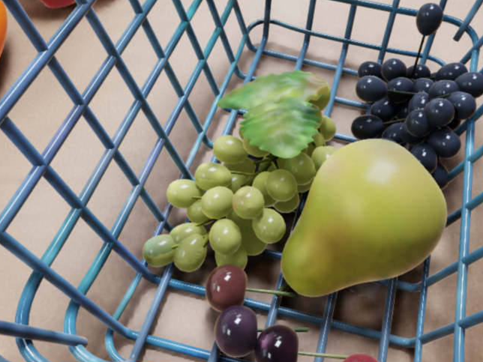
breadth of the green fruit at column 397, row 212 (cm) = 6.3
distance from the green grapes at column 277, row 113 to the cherry at column 229, row 288 (cm) = 9.0
